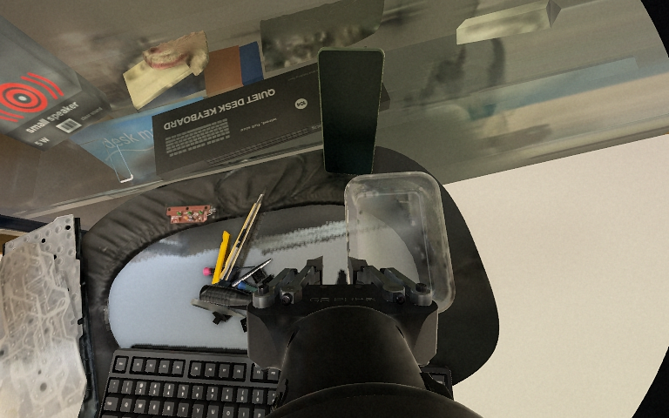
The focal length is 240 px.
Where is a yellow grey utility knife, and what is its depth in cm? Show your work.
Position in the image: (234, 252)
Edge pixels: (222, 286), (254, 203)
Size in pixels = sqrt((254 - 222)^2 + (286 - 203)^2) = 89 px
Actual size ≈ 12.2 cm
Distance = focal length * actual size / size in pixels = 240 * 12.2 / 89 = 32.9 cm
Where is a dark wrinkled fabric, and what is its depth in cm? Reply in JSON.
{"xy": [118, 241], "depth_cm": 37.9}
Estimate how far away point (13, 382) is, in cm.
32.3
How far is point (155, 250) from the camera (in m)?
0.374
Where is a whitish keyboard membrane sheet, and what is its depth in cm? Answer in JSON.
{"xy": [54, 246], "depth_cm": 37.8}
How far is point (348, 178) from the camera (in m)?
0.369
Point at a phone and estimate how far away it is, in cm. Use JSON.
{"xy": [346, 148], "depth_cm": 33.5}
